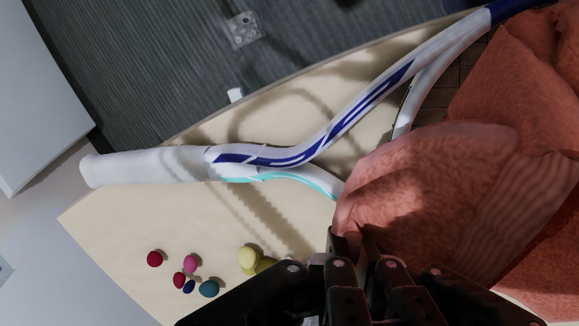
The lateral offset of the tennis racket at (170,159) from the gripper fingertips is 14 cm to the left.
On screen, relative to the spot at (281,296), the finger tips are higher.
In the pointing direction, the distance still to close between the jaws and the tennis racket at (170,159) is 11 cm.
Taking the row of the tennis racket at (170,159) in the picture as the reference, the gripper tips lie below it.
